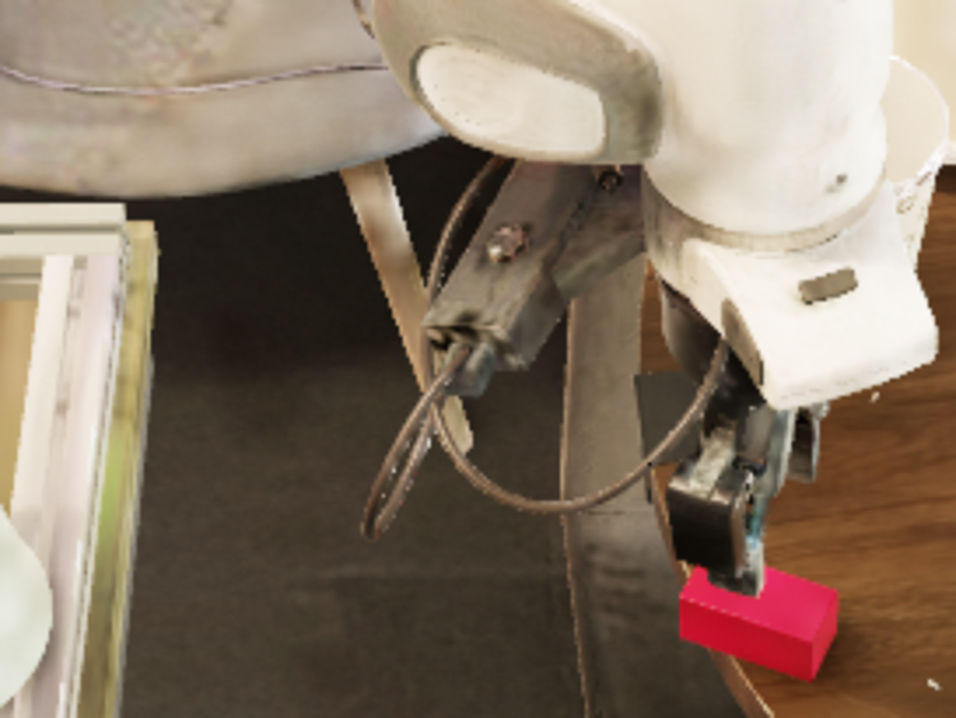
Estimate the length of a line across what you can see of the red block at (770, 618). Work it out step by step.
Actual size ≈ 6.5 cm
Endpoints: (683, 589), (833, 639)
Apparent size = √((833 − 683)² + (639 − 589)²) = 158 px
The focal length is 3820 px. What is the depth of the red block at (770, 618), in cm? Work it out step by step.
Distance = focal length × actual size ÷ apparent size = 3820 × 6.5 ÷ 158 = 157.2 cm
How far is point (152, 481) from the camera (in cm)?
296.3
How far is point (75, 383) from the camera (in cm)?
195.0
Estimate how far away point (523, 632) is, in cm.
286.1
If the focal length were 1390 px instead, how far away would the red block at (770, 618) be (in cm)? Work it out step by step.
Distance = focal length × actual size ÷ apparent size = 1390 × 6.5 ÷ 158 = 57.2 cm
